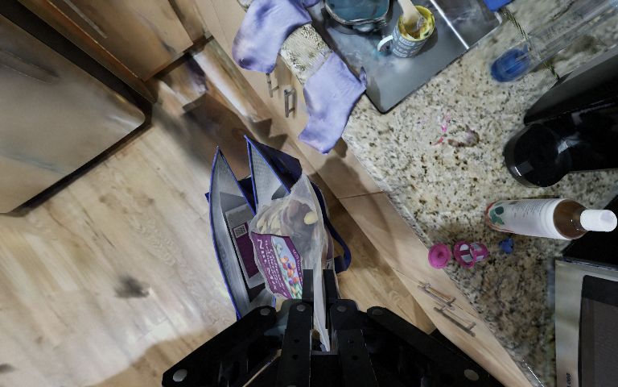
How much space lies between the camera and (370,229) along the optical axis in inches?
45.39

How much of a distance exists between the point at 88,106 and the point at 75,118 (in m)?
0.069

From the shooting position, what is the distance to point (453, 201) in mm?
593

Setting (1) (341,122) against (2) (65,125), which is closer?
(1) (341,122)

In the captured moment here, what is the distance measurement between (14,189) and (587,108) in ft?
5.979

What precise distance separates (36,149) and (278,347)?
1359 millimetres

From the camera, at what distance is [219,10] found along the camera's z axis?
910 millimetres

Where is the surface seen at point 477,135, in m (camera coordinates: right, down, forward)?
(0.360, -0.125, 0.603)

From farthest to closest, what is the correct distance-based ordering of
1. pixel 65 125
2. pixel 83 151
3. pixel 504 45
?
1. pixel 83 151
2. pixel 65 125
3. pixel 504 45

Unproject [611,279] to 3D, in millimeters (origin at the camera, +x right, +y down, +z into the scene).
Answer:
(505, 143, 472)

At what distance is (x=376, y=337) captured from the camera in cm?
14.2

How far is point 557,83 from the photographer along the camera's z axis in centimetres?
61.3

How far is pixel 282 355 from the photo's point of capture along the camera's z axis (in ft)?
0.379

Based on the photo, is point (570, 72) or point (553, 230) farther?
point (570, 72)

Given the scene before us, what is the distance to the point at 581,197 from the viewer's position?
61.3 centimetres

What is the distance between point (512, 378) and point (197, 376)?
1.040 metres

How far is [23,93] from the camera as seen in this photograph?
830 millimetres
